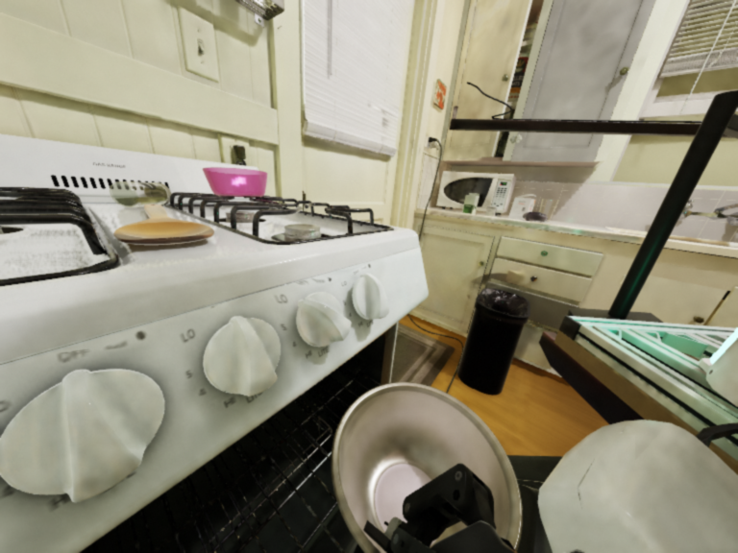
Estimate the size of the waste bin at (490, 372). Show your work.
True span ~ 59.5 cm
Edges: (472, 388), (508, 291)
Span in pixels = sqrt((508 - 472)**2 + (388 - 291)**2) = 103 px
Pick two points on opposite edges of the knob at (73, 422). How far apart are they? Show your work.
True span ~ 5.2 cm
Edges: (49, 388), (117, 482)
Span in pixels = sqrt((117 - 49)**2 + (482 - 388)**2) = 116 px
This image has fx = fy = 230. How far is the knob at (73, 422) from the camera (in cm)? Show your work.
Distance from the camera = focal length * true span / span in pixels = 230 * 5.2 / 116 = 10.3 cm
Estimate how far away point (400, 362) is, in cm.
141.2
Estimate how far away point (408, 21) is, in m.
1.237
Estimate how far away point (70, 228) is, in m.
0.344
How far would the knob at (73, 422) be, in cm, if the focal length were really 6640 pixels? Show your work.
Distance from the camera = focal length * true span / span in pixels = 6640 * 5.2 / 116 = 297.7 cm
